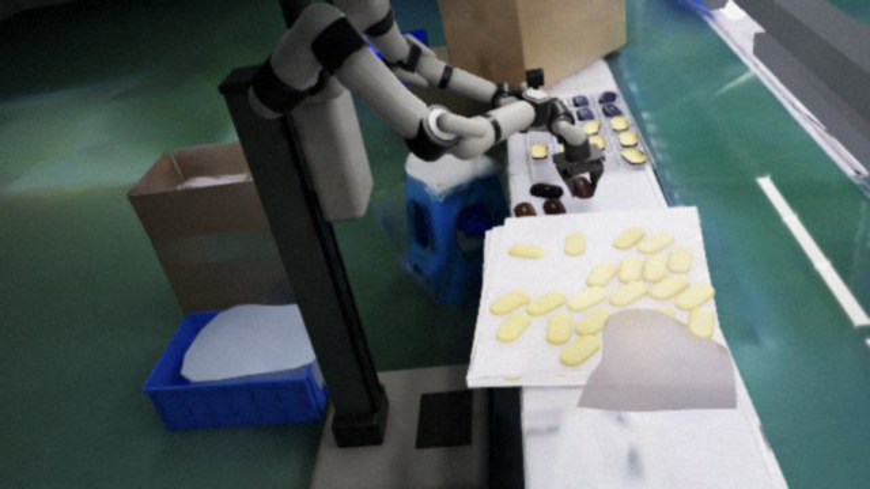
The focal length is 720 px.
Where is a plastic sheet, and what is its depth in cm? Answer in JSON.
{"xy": [693, 368], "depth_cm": 111.2}
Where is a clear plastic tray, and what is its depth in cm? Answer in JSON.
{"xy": [612, 158], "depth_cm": 181.7}
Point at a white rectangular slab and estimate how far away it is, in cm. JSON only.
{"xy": [533, 359], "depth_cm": 120.6}
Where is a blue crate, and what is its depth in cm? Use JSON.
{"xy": [210, 412], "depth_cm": 233.5}
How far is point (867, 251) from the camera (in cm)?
133.6
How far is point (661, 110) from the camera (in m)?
2.009
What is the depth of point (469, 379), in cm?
119.6
